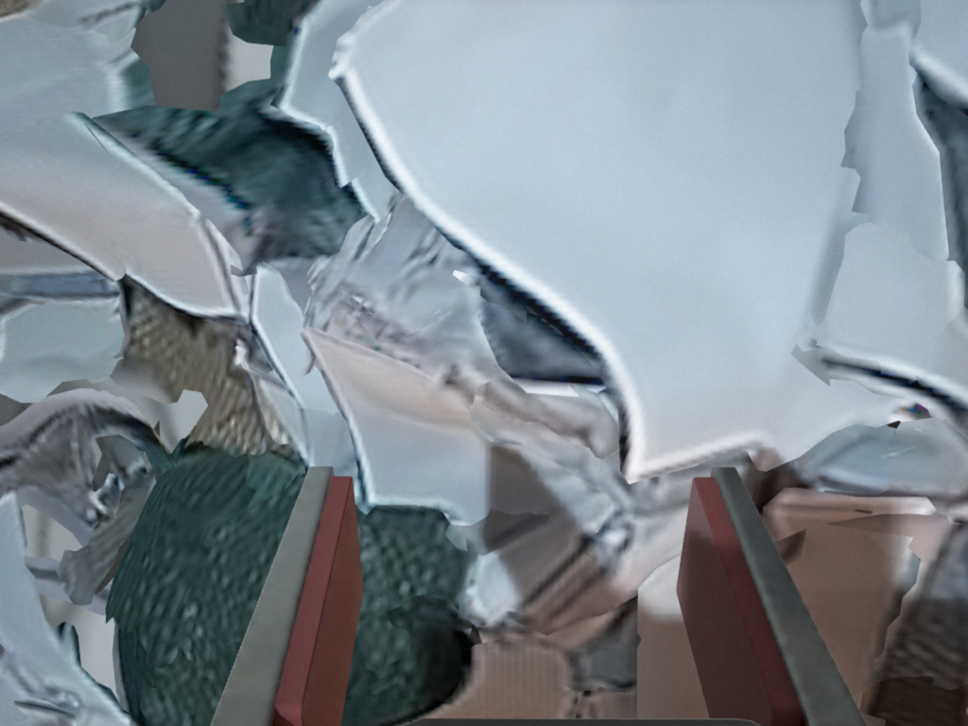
### How far does pixel (967, 725) sit to either side of the jaws, in cm?
Right 12.2 centimetres.

### how far from pixel (297, 475) are the gripper tips right now
Use cm.
11.4 centimetres.

### In the wrist camera's image, what's the vertical gap between pixel (967, 725) and the gripper's pointing direction, in cm?
Down 10.7 centimetres.

### Self-check: in my camera frame, up or down to aim at pixel (116, 143)?
Up.

### left or right of the gripper, pixel (116, 143)?
Left.

